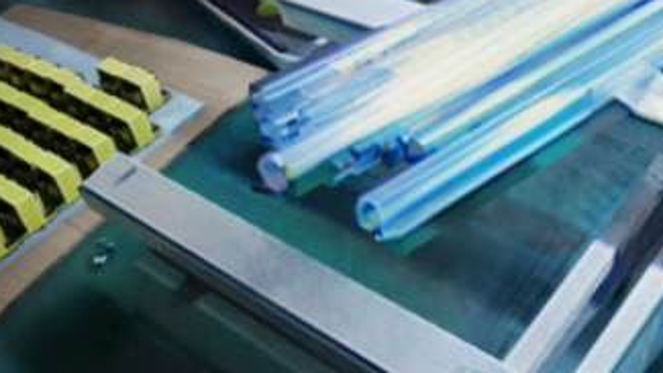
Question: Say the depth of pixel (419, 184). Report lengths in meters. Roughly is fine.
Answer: Looks like 0.27 m.

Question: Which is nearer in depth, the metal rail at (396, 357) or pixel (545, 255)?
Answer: Going with the metal rail at (396, 357).

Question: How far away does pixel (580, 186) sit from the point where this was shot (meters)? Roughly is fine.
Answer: 0.42 m, roughly.

